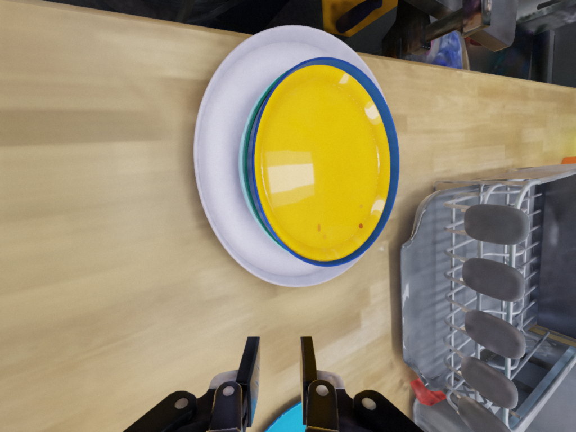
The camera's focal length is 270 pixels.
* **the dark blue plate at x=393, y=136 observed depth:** 293mm
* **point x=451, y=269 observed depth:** 351mm
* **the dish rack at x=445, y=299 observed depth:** 407mm
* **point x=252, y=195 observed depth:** 213mm
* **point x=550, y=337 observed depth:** 506mm
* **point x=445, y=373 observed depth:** 430mm
